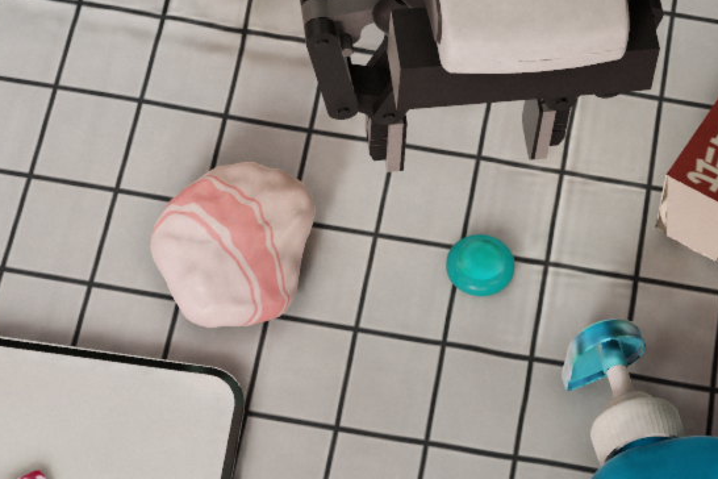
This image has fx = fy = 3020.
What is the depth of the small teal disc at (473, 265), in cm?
128.8
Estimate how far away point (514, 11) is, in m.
1.011
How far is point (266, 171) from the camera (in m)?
1.277
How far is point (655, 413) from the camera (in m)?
1.201
